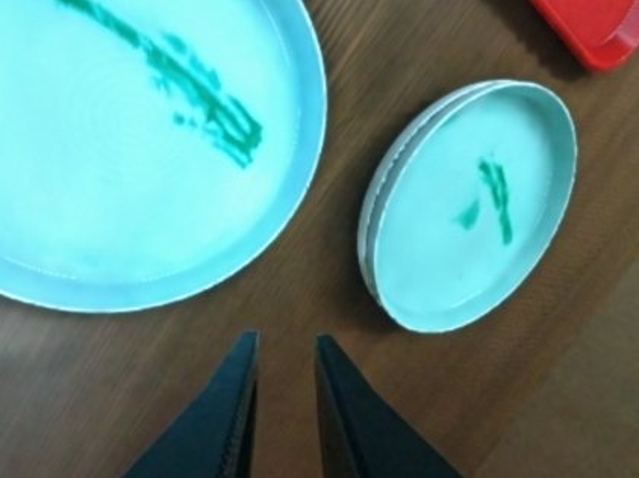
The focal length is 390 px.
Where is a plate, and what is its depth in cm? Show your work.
Pixel: (445, 236)
Endpoints: (397, 321), (543, 87)
Span in pixels = sqrt((543 - 397)**2 + (321 - 87)**2) = 276 px
Physical span ~ 18.6 cm
Distance from the camera = focal length * physical span / span in pixels = 390 * 18.6 / 276 = 26.3 cm
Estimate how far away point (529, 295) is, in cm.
40.2
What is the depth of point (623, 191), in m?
0.40
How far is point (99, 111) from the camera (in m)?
0.18
